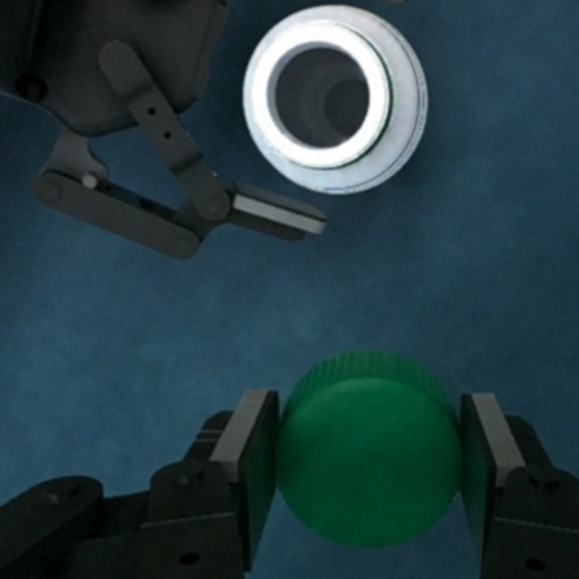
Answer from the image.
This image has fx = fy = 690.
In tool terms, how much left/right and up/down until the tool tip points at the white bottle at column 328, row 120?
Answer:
Left: 2.4 cm, then up: 7.0 cm
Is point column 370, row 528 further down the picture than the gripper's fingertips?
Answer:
Yes
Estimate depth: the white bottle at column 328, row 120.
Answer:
35.2 cm
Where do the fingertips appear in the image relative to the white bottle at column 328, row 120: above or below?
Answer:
Below
